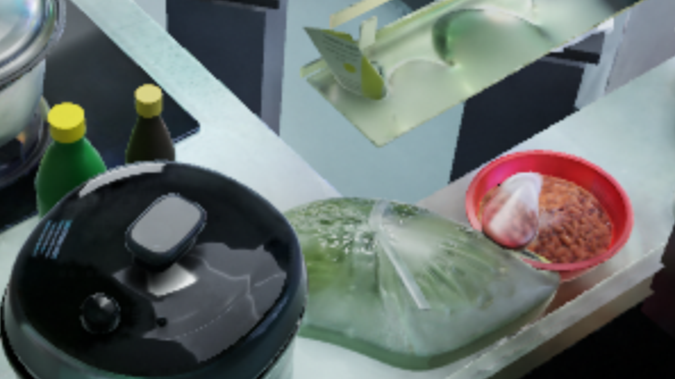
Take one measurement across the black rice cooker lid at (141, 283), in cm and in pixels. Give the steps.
True size ~ 26.4 cm
Edges: (43, 217), (267, 367)
Apparent size = sqrt((267 - 43)**2 + (367 - 217)**2) = 270 px
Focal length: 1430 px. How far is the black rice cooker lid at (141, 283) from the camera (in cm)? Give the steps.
Distance = focal length * true size / apparent size = 1430 * 26.4 / 270 = 139.8 cm
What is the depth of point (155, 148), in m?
1.545
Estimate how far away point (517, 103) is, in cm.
190.4
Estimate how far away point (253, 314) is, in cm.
130.5
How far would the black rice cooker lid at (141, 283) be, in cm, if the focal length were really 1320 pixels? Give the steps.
Distance = focal length * true size / apparent size = 1320 * 26.4 / 270 = 129.1 cm
